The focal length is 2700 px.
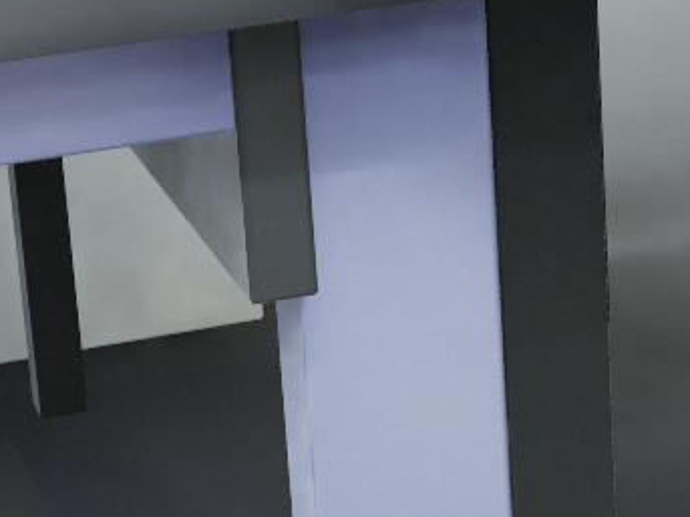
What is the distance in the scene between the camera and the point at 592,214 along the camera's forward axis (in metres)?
1.201

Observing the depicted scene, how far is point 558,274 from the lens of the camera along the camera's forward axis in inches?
47.46

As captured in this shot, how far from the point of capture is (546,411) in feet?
4.018

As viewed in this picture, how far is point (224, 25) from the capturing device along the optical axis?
0.882 metres
